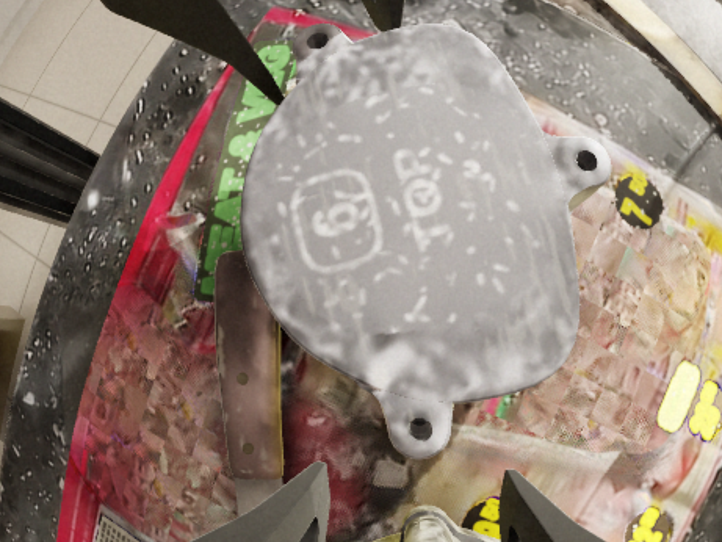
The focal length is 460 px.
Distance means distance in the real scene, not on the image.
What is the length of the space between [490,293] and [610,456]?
10.7 cm

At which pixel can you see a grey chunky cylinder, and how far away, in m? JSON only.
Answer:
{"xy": [467, 251], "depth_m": 0.112}

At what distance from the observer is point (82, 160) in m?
0.500

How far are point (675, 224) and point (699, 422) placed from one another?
0.089 metres

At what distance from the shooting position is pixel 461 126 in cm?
11.7

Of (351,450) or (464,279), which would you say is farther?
(351,450)

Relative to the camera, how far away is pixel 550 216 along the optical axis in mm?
111

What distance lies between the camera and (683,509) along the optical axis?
5.62 inches

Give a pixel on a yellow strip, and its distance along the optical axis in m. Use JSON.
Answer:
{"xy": [702, 82], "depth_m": 0.171}

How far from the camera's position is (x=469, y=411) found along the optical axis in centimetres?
16.5

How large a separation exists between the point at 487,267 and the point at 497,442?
0.285 feet

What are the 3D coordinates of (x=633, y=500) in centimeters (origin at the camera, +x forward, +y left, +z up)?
(14.9, -11.4, -9.5)

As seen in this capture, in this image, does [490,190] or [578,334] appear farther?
[578,334]

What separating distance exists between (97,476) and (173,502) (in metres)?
0.045

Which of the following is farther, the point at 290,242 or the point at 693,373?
the point at 693,373

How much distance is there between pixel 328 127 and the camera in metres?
0.121

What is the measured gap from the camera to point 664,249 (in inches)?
6.44

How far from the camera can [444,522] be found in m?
0.138

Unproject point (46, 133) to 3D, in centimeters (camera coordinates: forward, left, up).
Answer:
(42.6, 36.3, 16.8)
